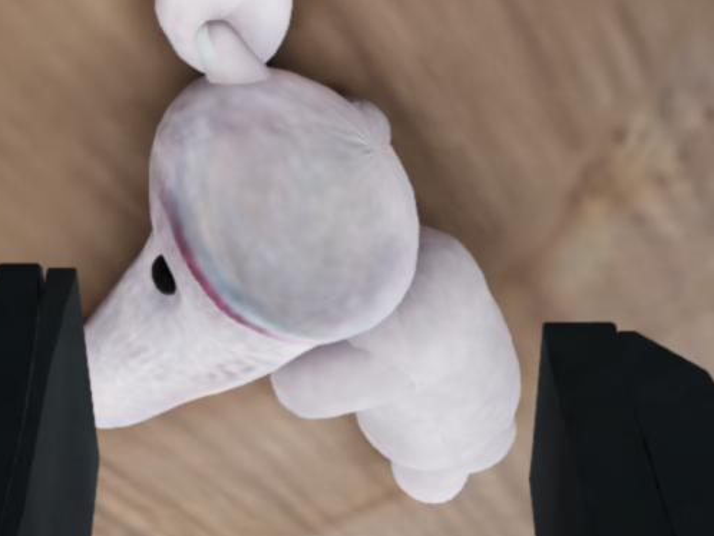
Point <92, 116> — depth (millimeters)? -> 136 mm
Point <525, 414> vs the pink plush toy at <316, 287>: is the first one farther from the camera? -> yes
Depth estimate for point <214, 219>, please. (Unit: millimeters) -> 117 mm
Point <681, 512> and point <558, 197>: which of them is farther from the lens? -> point <558, 197>
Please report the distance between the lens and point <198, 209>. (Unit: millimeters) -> 117 mm
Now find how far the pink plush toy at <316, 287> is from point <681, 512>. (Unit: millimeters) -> 46 mm
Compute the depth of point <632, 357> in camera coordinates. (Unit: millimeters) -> 102 mm
